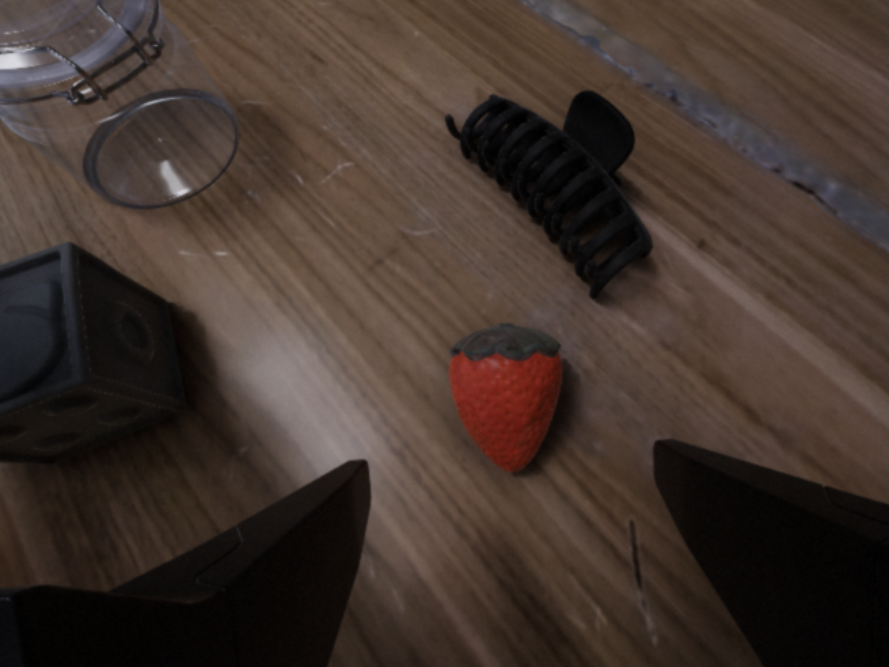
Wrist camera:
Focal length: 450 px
The real width of the red strawberry is roughly 3.8 centimetres.
Along its longest axis, the red strawberry measures 5.4 centimetres.
From the camera's viewpoint, the closer of the clear hinged jar and the dark grey block is the dark grey block.
